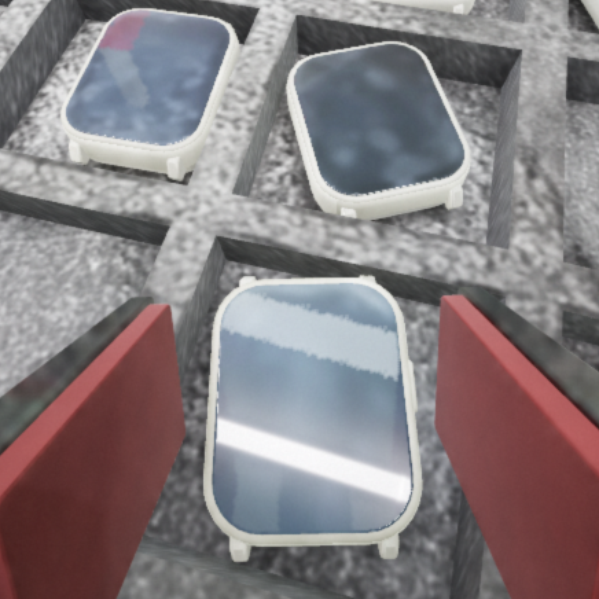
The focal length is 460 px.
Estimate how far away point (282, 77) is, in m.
0.125
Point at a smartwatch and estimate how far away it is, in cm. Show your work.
Position in the image: (342, 357)
Edges: (310, 279), (313, 545)
Apparent span = √((313 - 310)² + (545 - 279)²) = 266 px
Actual span ≈ 4.6 cm
Distance = focal length · actual span / apparent span = 460 · 4.6 / 266 = 8.0 cm
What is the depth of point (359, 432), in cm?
8.1
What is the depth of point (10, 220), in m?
0.115
